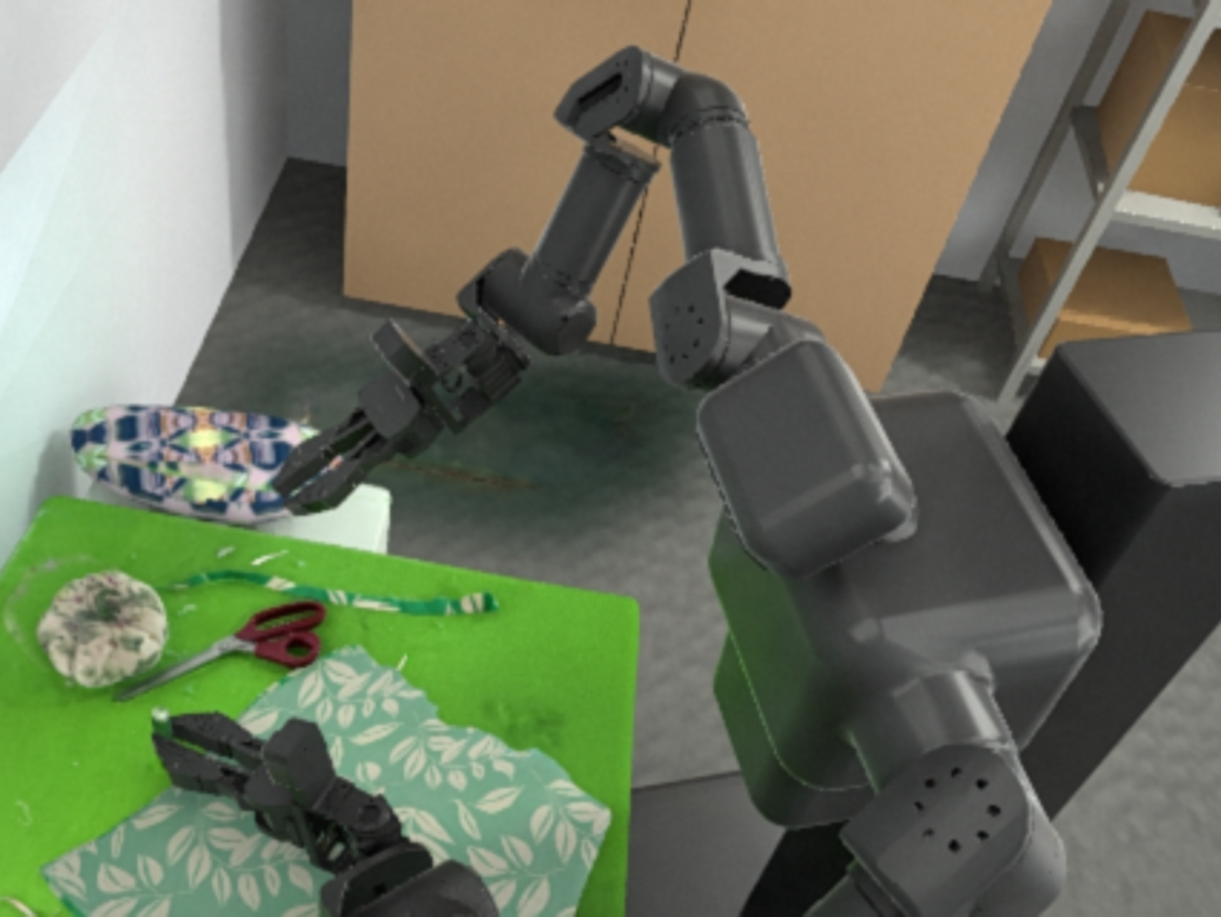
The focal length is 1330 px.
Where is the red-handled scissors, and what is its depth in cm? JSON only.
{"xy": [247, 640], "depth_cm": 141.6}
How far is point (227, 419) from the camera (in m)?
2.011
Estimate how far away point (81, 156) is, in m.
1.950
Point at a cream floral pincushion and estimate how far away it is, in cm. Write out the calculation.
Location: (130, 631)
Edges: (40, 647), (162, 610)
Size in the image = sqrt((162 - 40)**2 + (647 - 610)**2) = 127 px
Real size ~ 12.5 cm
Distance = focal length * real size / size in the image = 1330 * 12.5 / 127 = 130.9 cm
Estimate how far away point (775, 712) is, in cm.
103.1
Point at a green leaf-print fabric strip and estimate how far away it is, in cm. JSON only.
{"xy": [428, 608], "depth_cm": 148.4}
